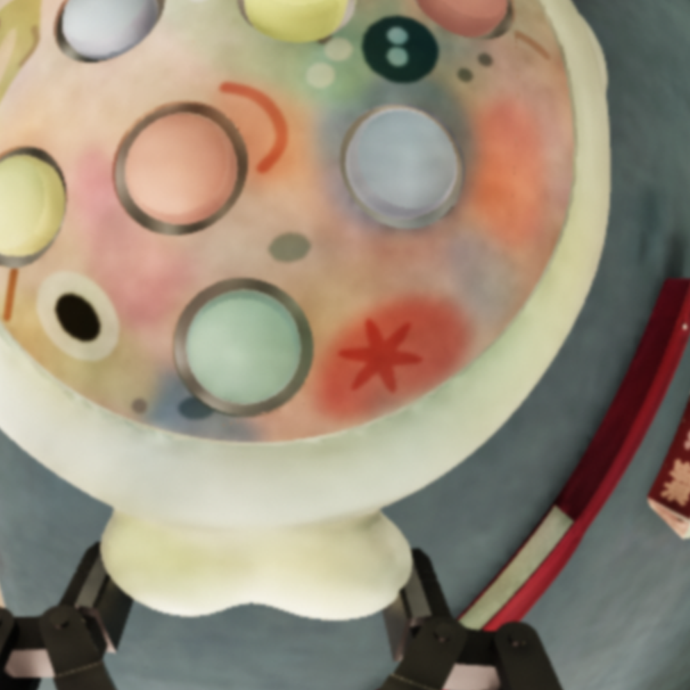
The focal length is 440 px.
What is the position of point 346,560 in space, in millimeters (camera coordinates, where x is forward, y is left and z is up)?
(100, -2, -53)

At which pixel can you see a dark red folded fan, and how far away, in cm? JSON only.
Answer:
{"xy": [532, 567], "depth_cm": 19.0}

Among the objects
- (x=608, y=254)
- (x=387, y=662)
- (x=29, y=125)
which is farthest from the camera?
(x=387, y=662)

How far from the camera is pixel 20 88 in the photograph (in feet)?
0.200

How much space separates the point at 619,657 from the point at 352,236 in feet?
1.332

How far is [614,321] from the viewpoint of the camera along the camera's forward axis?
192 millimetres

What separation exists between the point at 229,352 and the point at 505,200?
0.196 ft

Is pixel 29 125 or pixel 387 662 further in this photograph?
pixel 387 662

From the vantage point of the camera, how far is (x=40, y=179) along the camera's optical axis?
0.209 feet

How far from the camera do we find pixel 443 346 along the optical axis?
0.271 feet

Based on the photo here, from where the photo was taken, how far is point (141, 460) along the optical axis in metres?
0.078

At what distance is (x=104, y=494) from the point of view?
0.085 metres

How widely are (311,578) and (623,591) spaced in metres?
0.271

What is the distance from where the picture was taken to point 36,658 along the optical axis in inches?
2.79

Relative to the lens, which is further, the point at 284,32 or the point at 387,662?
the point at 387,662

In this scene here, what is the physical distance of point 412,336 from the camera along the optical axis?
0.081 meters

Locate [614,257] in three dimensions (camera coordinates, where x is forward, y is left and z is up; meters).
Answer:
(0.187, -0.135, 0.040)

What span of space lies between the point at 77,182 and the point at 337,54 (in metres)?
0.056
